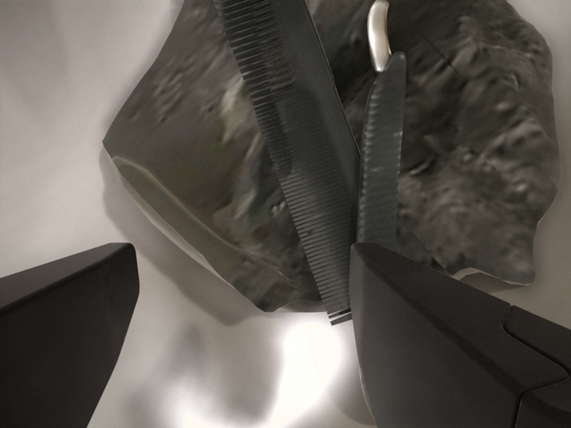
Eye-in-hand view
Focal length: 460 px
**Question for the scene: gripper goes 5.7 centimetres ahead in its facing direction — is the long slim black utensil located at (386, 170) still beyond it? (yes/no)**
yes

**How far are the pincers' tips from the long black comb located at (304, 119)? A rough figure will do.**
9 centimetres

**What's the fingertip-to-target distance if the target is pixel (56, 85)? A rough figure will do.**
13 centimetres

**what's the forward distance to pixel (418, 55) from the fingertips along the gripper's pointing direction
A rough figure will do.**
9 centimetres

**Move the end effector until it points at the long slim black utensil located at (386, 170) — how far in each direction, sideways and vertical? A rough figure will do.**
right 4 centimetres and up 0 centimetres

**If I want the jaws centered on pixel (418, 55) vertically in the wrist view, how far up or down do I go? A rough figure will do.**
up 4 centimetres

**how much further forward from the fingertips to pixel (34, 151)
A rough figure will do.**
10 centimetres

